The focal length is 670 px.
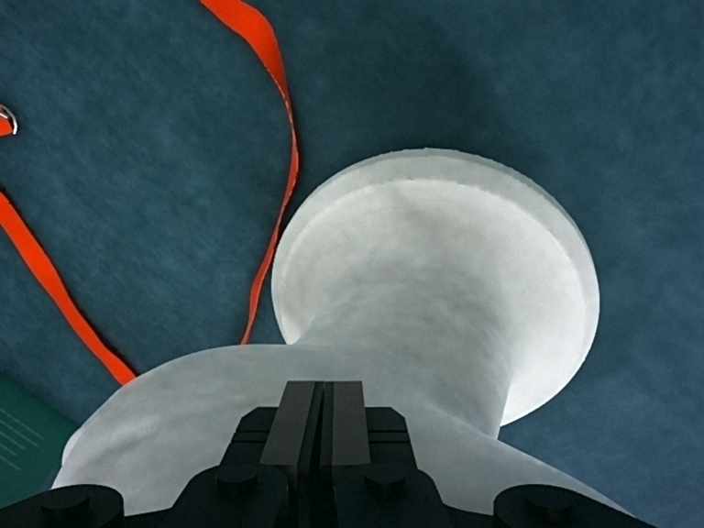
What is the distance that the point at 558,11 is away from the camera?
0.303m

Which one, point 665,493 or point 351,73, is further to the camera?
point 665,493

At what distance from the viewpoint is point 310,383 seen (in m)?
0.118

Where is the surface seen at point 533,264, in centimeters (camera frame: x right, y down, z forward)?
(7.2, 0.0, 26.5)

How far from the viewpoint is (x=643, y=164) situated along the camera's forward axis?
32.9cm

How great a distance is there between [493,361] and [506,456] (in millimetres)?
89

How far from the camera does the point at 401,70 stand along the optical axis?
328 mm

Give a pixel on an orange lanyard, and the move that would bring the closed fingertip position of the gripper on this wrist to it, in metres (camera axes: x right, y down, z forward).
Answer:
(254,24), offset (-0.043, -0.149, 0.209)

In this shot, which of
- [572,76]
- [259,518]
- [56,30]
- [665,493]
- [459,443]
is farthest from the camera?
[665,493]

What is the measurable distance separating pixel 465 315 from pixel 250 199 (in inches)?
7.03

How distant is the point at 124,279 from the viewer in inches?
16.62

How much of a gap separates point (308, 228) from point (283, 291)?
0.035 meters

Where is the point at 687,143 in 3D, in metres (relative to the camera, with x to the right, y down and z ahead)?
(0.160, -0.058, 0.320)

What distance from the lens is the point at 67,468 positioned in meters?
0.165

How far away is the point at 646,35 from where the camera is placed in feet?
0.988

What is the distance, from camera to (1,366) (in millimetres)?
481

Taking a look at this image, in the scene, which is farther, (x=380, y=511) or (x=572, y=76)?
(x=572, y=76)

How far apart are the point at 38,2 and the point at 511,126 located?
24.9 centimetres
